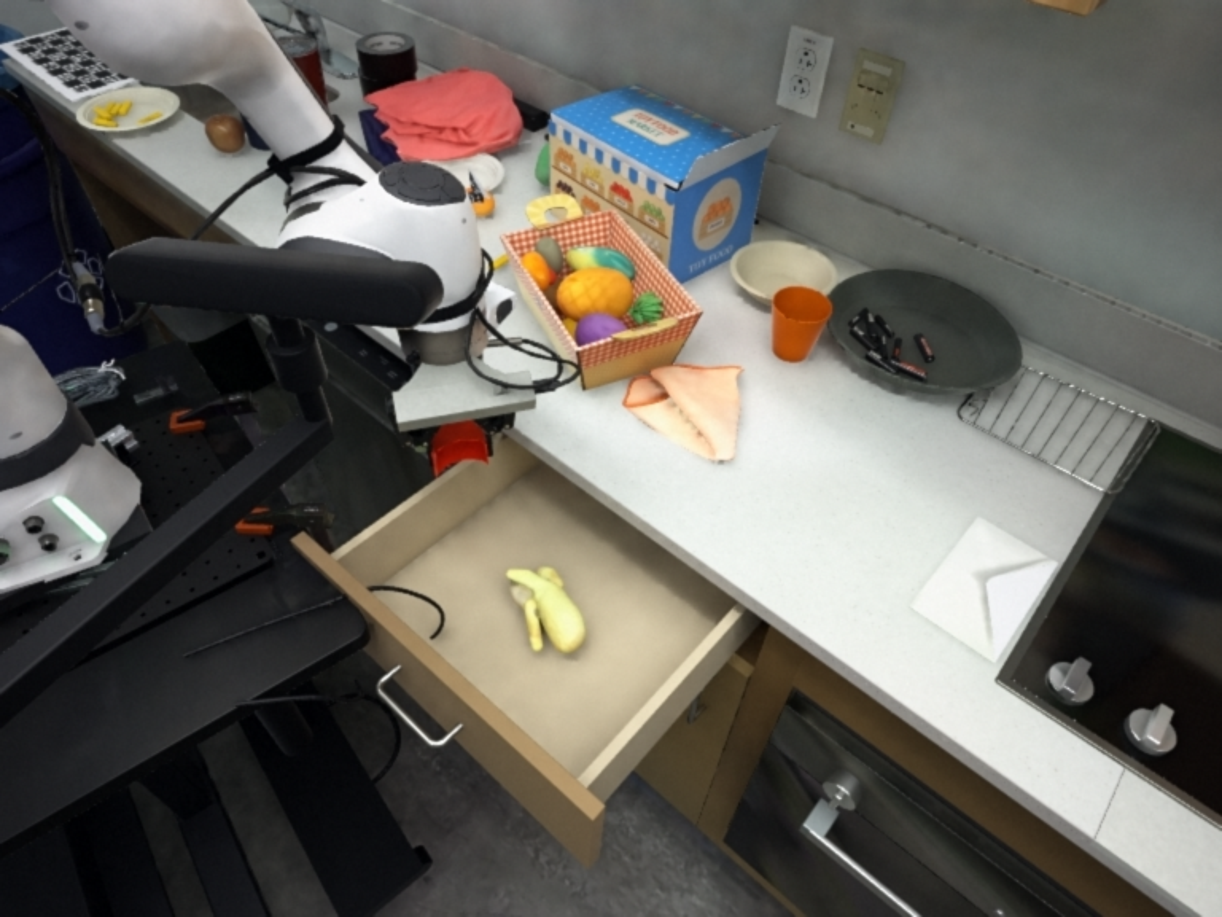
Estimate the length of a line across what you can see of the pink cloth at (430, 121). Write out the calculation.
Physical size ~ 24.5 cm
Opposite edges: (382, 134), (513, 101)
Size in the image = sqrt((513 - 382)**2 + (134 - 101)**2) = 135 px
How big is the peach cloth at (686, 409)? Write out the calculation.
Physical size ~ 15.1 cm
Opposite edges: (622, 405), (739, 414)
Size in the image = sqrt((739 - 622)**2 + (414 - 405)**2) = 117 px
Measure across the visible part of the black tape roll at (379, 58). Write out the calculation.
Physical size ~ 11.0 cm
Opposite edges: (358, 60), (414, 52)
Size in the image = sqrt((414 - 358)**2 + (60 - 52)**2) = 57 px
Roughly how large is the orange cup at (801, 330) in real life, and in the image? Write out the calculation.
Physical size ~ 10.2 cm
Opposite edges: (801, 286), (801, 361)
Size in the image = 361 - 286 = 75 px
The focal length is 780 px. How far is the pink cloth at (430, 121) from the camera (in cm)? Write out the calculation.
Depth = focal length * physical size / size in the image = 780 * 24.5 / 135 = 141.6 cm
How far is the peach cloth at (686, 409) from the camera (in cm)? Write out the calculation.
Depth = focal length * physical size / size in the image = 780 * 15.1 / 117 = 100.7 cm
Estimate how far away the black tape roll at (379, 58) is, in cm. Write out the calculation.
Depth = focal length * physical size / size in the image = 780 * 11.0 / 57 = 150.5 cm
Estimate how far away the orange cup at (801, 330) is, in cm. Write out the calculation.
Depth = focal length * physical size / size in the image = 780 * 10.2 / 75 = 106.1 cm
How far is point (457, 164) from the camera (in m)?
1.410
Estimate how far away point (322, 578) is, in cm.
88.0
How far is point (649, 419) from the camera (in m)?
0.994
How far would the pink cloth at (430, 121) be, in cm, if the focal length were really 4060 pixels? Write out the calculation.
Depth = focal length * physical size / size in the image = 4060 * 24.5 / 135 = 736.8 cm
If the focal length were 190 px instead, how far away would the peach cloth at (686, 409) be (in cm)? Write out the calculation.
Depth = focal length * physical size / size in the image = 190 * 15.1 / 117 = 24.5 cm
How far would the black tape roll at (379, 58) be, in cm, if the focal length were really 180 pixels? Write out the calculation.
Depth = focal length * physical size / size in the image = 180 * 11.0 / 57 = 34.7 cm
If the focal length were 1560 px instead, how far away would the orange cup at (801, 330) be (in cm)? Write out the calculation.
Depth = focal length * physical size / size in the image = 1560 * 10.2 / 75 = 212.2 cm
